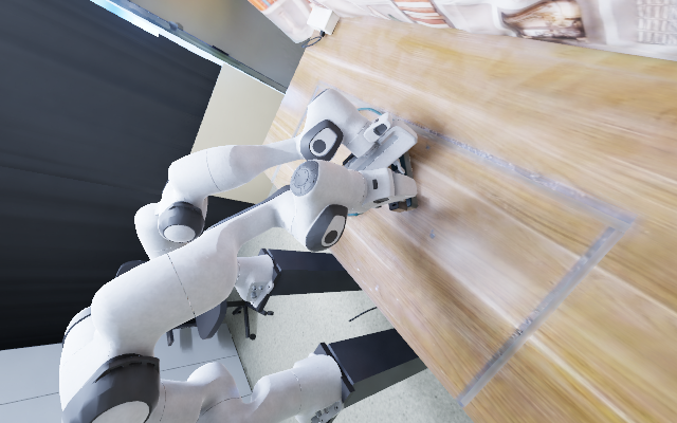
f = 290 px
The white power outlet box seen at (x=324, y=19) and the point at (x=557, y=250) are 1.114 m apart.
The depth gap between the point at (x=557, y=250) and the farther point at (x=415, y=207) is 0.216 m.
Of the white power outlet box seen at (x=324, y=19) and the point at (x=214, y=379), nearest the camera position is the point at (x=214, y=379).
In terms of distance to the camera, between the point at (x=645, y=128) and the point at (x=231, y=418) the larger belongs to the point at (x=231, y=418).
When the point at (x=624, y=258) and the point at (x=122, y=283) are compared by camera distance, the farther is the point at (x=624, y=258).
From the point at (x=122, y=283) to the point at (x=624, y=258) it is 0.784 m.
